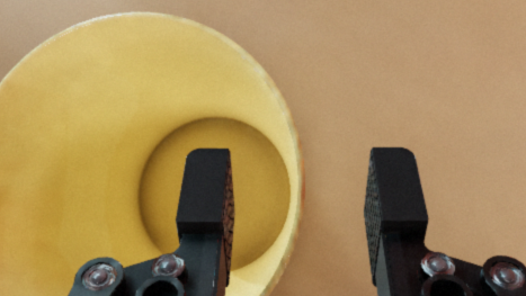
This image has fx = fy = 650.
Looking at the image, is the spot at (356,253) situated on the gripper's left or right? Right
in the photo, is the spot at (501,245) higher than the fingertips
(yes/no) No
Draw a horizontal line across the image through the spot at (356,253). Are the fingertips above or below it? Above
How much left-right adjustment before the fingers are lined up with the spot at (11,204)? Left: 2.7 in
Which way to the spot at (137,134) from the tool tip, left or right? Left
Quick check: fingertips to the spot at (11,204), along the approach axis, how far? About 0.8 in
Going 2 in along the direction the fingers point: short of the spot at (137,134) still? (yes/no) Yes
